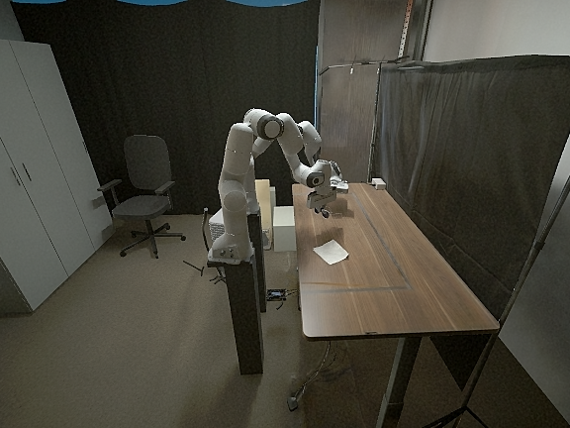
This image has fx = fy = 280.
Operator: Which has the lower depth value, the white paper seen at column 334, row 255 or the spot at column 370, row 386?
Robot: The white paper seen at column 334, row 255, by the look of it.
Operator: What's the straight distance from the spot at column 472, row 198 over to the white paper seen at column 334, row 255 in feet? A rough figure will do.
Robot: They're about 2 feet apart.
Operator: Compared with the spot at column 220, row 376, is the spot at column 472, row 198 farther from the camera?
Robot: No.
